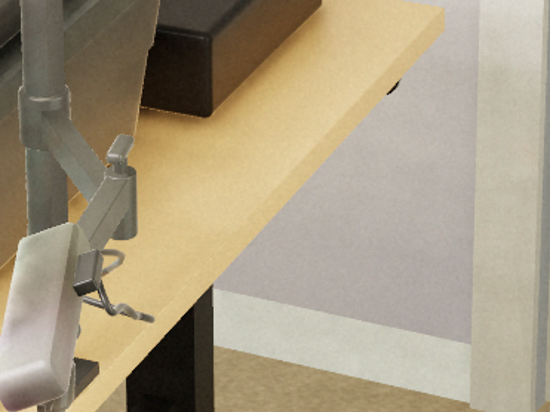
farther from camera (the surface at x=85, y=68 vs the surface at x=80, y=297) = The surface at x=85, y=68
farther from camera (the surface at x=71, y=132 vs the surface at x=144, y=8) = The surface at x=144, y=8
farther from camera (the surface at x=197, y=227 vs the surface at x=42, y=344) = The surface at x=197, y=227
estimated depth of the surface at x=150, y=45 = 3.54 m
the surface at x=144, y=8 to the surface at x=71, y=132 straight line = 0.51 m
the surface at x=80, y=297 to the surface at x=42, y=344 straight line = 0.08 m
